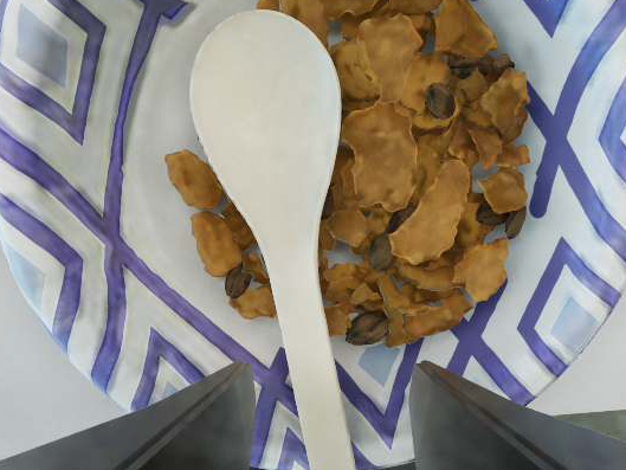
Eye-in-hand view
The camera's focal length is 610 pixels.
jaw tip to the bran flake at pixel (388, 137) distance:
2.7 inches
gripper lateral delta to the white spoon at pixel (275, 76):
left by 0.5 inches
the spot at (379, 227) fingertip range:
2.5 inches
